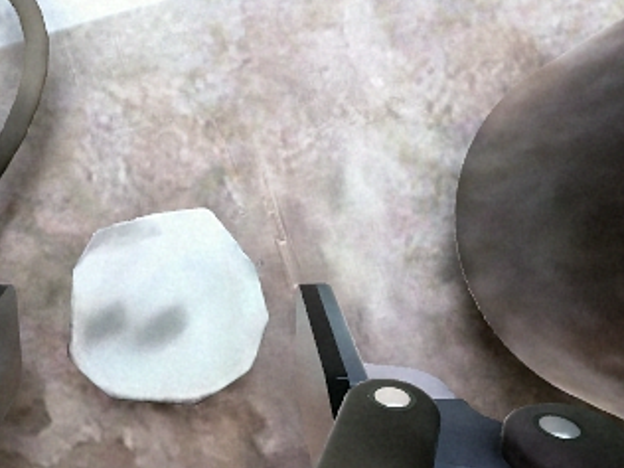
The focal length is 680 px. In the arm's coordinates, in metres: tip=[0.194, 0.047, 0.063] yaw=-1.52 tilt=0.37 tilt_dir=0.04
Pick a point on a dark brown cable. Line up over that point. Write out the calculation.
Dark brown cable: pixel (26, 107)
Going straight down, the gripper lands at: (167, 317)
Offset right in the image ≈ -0.028 m
Offset up in the image ≈ 0.043 m
Image right, in the arm's axes = (cos(yaw), sin(yaw)) = (cos(-1.52), sin(-1.52)) = (0.051, -0.999)
Image up, in the arm's axes = (-sin(yaw), cos(yaw)) = (0.999, 0.051)
Move = offset right · image right + offset up · image up = -0.028 · (0.051, -0.999) + 0.043 · (0.999, 0.051) = (0.042, 0.030) m
Goal = tip + move = (0.194, 0.047) + (0.042, 0.030) = (0.236, 0.077) m
Distance to move = √(0.042² + 0.030²) = 0.052 m
Lined up before the move (within 0.02 m)? 0.052 ≥ 0.02, so no
